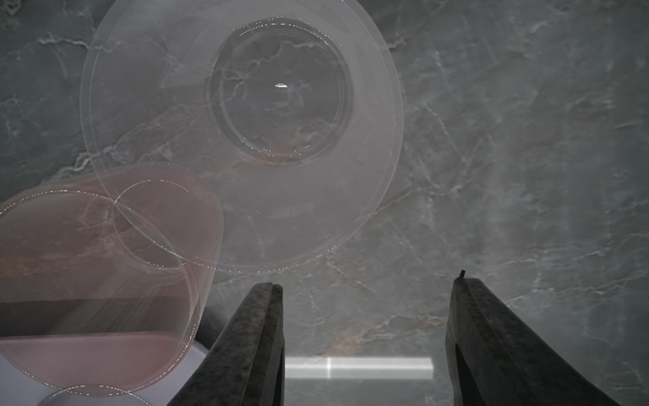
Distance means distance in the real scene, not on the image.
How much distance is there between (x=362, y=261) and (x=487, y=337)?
0.528 feet

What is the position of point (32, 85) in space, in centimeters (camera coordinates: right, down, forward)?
(-12.6, -5.1, 22.2)

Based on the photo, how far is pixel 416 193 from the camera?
0.229m

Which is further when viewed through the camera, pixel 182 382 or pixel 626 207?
pixel 182 382

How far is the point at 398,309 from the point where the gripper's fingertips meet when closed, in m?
0.148

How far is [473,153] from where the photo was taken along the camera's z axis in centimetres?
22.3

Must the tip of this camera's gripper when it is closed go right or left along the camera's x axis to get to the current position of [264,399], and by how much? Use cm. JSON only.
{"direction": "left", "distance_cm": 1.6}

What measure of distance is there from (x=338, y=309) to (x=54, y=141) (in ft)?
0.492

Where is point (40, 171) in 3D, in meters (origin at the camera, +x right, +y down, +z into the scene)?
(-0.128, -0.014, 0.233)

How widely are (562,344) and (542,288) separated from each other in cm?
3.2

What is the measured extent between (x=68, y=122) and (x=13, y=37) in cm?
4.0

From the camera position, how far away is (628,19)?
205 mm

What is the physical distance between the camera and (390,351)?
0.252 meters

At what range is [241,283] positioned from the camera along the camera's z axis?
24.5cm

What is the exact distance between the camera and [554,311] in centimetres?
24.3

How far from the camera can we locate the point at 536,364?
71mm

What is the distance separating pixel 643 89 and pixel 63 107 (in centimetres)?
24.6

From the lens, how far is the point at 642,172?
222 mm

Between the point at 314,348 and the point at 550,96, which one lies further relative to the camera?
the point at 314,348

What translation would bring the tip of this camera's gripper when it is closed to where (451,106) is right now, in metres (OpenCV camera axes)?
(0.045, -0.062, 0.114)

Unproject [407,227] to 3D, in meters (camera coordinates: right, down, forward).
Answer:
(0.038, 0.011, 0.234)

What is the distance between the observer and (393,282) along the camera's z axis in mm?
242

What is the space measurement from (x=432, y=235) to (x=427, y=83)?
6.8 cm

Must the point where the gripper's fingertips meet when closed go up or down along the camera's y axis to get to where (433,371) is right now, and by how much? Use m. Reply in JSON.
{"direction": "down", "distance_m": 0.062}

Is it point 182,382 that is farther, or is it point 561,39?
point 182,382
